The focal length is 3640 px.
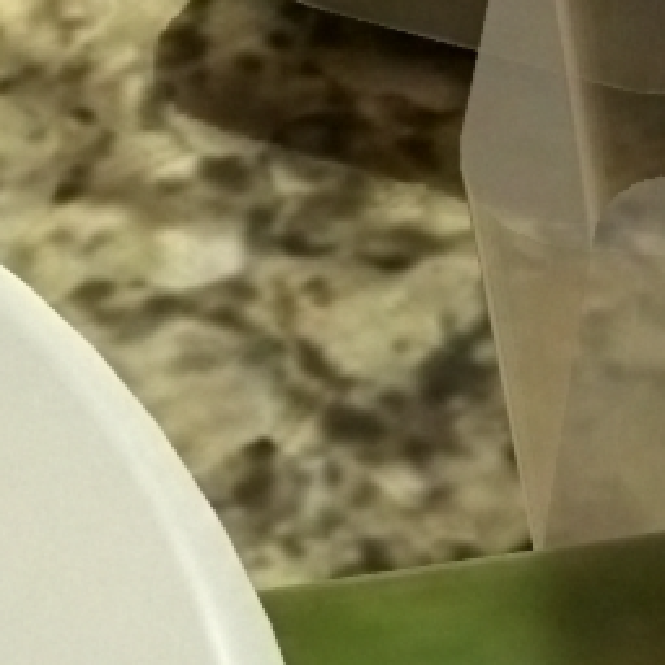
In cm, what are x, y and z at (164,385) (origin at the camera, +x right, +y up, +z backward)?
(-2.0, -0.6, -42.4)

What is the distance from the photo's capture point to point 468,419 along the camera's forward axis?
41.6 cm

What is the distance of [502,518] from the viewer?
0.41 meters

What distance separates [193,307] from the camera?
1.419ft

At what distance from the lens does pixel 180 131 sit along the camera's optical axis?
17.83 inches

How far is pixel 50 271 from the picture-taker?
439mm

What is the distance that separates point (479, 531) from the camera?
405 millimetres

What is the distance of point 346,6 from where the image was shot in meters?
0.46

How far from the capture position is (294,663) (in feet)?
0.98

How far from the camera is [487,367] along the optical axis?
0.42 meters
